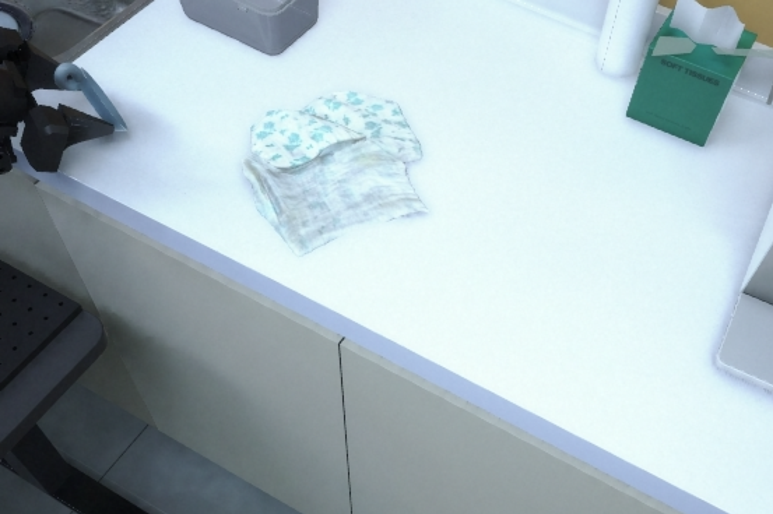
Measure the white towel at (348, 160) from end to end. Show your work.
Physical size ≈ 21.3 cm
Edges: (254, 194), (416, 137)
Apparent size = √((416 - 254)² + (194 - 137)²) = 172 px
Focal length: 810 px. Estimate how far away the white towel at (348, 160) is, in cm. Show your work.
Depth = focal length × physical size / apparent size = 810 × 21.3 / 172 = 100.3 cm
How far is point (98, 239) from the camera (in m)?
1.06
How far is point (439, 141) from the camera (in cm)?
101.2
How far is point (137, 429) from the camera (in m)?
1.69
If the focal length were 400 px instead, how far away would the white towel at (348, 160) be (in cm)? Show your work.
Depth = focal length × physical size / apparent size = 400 × 21.3 / 172 = 49.5 cm
